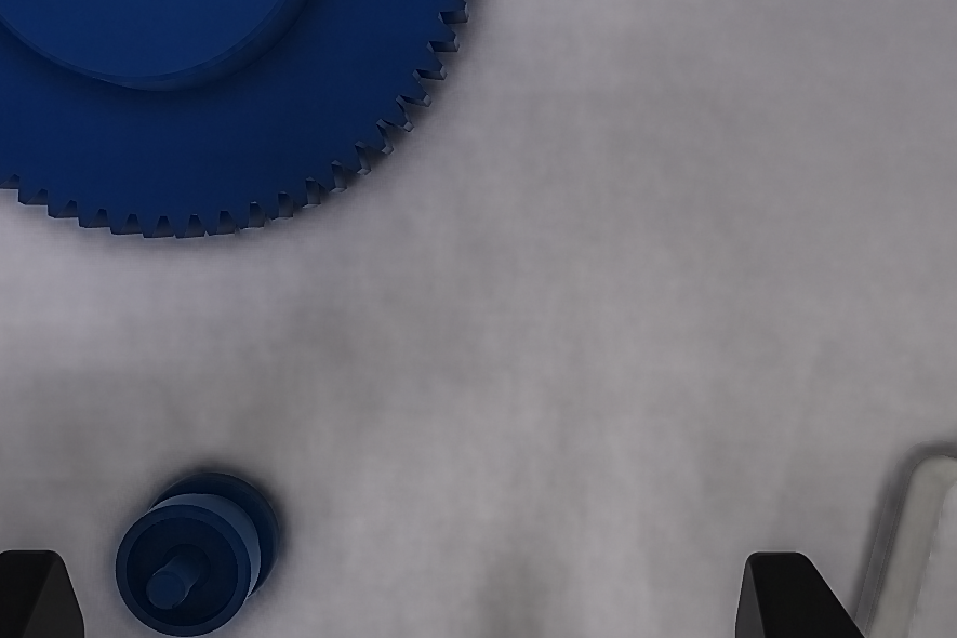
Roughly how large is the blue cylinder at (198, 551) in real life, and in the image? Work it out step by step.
Physical size ≈ 1.9 cm
Edge pixels: (137, 617), (257, 490)
Size in pixels = sqrt((257 - 137)^2 + (617 - 490)^2) = 175 px
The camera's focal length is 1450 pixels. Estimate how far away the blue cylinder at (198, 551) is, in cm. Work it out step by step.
Depth = focal length * physical size / size in pixels = 1450 * 1.9 / 175 = 15.7 cm
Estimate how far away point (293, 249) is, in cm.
15.5
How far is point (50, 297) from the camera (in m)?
0.156
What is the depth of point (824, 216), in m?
0.155
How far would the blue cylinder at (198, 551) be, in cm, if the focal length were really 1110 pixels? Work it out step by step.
Depth = focal length * physical size / size in pixels = 1110 * 1.9 / 175 = 12.1 cm
